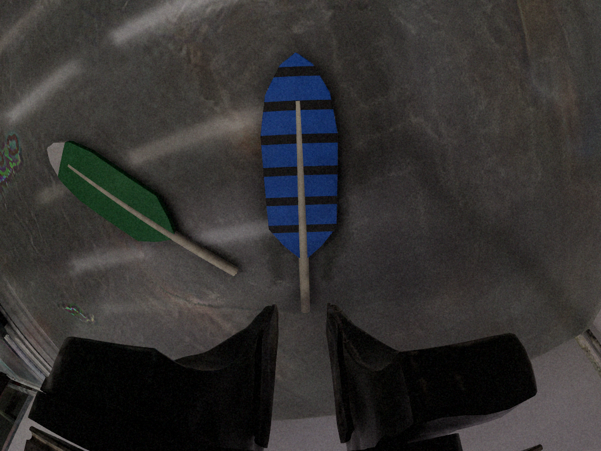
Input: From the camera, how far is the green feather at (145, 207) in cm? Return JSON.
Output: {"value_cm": 12.7}
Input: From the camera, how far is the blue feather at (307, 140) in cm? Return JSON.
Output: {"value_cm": 11.3}
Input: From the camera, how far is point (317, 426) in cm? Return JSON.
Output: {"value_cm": 27.3}
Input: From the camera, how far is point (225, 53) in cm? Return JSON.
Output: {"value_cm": 9.9}
